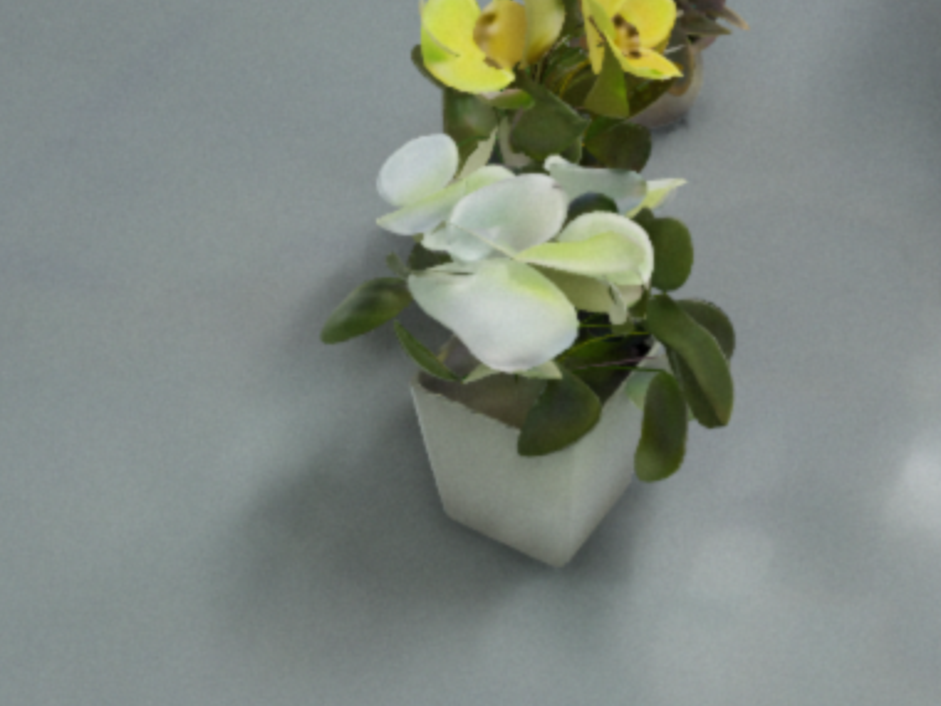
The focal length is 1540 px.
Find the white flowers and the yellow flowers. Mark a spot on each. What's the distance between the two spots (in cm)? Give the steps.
White flowers: pixel (503, 459), depth: about 52.4 cm
Yellow flowers: pixel (503, 102), depth: about 56.2 cm
Difference across the image: about 12.5 cm
Depth difference = 56.2 - 52.4 = 3.8 cm
Straight-line distance = sqrt(difference across the image^2 + depth difference^2) = sqrt(12.5^2 + 3.8^2) = 13.1 cm
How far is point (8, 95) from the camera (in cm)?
81.1
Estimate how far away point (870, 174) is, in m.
0.75
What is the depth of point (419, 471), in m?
0.59
